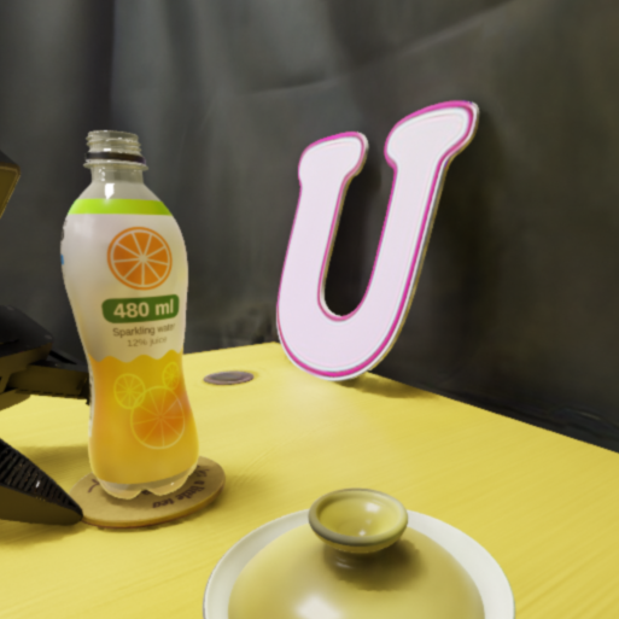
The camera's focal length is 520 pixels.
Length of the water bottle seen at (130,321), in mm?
around 199 millimeters
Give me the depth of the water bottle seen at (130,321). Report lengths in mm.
around 283 millimeters
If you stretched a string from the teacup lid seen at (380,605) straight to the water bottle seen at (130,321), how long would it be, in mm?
around 210 millimeters
